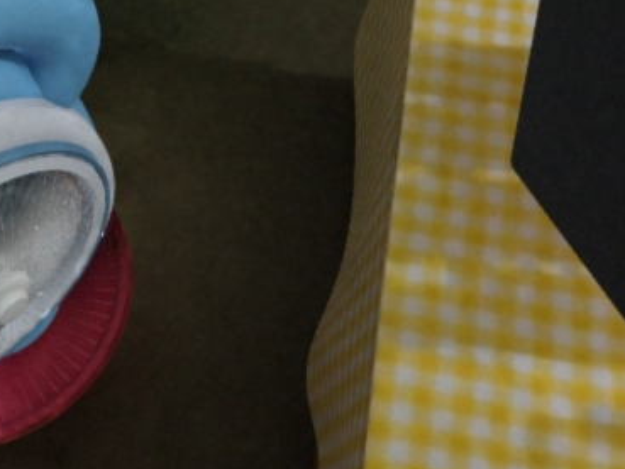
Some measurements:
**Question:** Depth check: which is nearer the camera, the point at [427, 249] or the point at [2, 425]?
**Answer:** the point at [427, 249]

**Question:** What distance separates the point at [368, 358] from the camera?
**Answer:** 17.0 inches

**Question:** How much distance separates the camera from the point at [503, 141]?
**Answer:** 18.4 inches

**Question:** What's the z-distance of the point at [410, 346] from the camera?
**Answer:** 16.5 inches

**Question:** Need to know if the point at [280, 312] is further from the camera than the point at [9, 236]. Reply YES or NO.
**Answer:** YES

